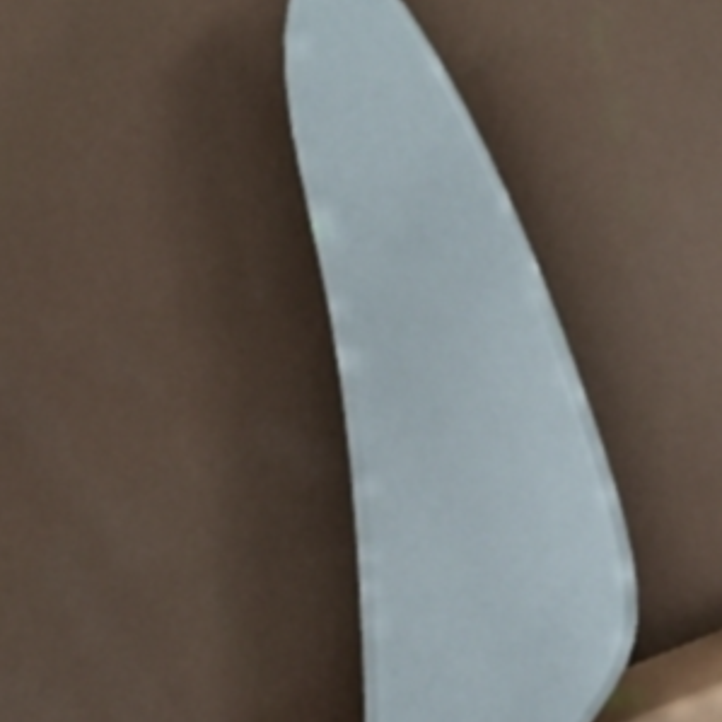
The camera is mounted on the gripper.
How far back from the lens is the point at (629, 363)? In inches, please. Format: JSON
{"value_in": 7.0}
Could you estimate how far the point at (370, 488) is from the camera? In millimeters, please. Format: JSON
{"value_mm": 163}
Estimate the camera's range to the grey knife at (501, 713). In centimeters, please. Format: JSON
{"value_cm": 16.5}
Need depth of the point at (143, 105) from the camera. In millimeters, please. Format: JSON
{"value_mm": 176}
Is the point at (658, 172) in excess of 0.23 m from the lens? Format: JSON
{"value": false}
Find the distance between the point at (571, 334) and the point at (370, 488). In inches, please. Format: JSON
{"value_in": 1.2}
